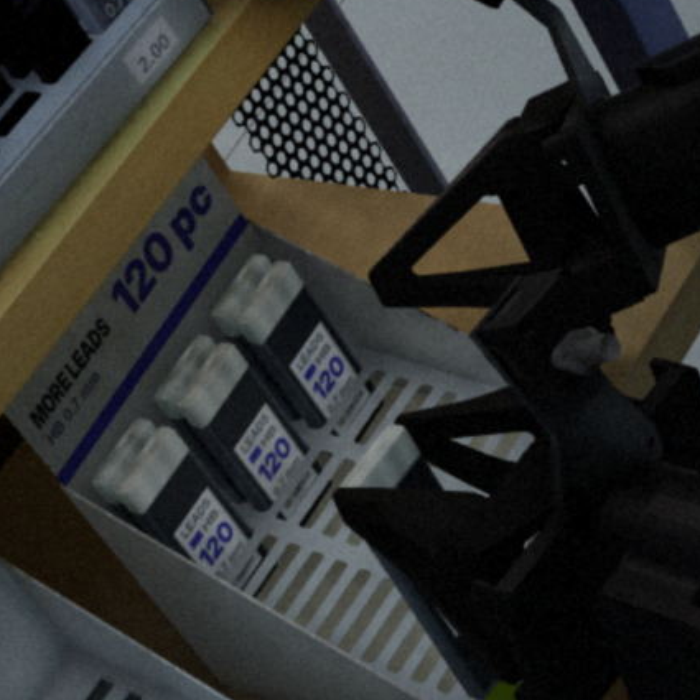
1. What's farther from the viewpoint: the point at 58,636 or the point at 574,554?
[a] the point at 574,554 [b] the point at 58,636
b
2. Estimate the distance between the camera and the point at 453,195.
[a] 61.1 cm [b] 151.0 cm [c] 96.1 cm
c
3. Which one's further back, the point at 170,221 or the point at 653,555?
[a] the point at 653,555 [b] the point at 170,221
b
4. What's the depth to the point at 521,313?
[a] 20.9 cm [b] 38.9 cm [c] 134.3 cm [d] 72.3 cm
d
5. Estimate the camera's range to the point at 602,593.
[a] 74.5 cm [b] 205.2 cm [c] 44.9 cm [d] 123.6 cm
a
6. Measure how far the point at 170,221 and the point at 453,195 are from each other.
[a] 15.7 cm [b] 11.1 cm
b
